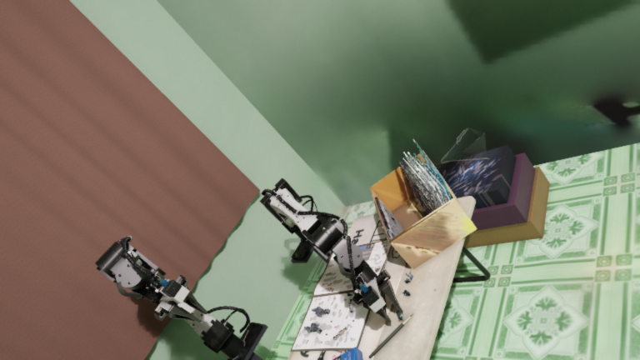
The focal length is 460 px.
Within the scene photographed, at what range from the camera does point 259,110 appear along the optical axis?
2062 millimetres

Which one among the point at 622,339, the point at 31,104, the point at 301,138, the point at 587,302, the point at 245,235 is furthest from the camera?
the point at 301,138

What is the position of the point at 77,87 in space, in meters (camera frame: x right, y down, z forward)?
(-0.808, -0.310, 1.549)

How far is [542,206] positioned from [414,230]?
531 mm

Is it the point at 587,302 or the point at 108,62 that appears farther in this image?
the point at 108,62

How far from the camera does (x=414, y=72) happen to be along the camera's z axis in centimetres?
156.2

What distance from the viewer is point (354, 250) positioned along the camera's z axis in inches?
41.12

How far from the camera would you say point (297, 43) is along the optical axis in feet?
5.547

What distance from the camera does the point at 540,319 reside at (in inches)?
47.24

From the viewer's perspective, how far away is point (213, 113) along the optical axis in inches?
75.32

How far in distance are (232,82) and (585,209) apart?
4.645 ft

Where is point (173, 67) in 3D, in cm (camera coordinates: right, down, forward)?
(-57.8, -44.3, 183.2)

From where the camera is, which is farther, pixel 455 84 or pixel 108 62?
pixel 108 62

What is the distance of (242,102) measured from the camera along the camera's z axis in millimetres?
2022

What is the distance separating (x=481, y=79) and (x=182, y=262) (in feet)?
3.941

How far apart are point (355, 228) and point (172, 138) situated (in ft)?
2.520

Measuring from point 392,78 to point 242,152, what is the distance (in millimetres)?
721

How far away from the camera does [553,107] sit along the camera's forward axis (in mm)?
1437

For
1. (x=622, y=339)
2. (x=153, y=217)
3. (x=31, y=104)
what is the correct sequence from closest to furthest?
(x=622, y=339) < (x=31, y=104) < (x=153, y=217)

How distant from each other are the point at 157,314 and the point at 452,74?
3.691 ft

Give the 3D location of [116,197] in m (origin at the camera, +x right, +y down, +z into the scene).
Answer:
(-0.684, 0.057, 1.558)

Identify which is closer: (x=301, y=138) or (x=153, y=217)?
(x=153, y=217)

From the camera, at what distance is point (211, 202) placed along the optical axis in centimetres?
178.8
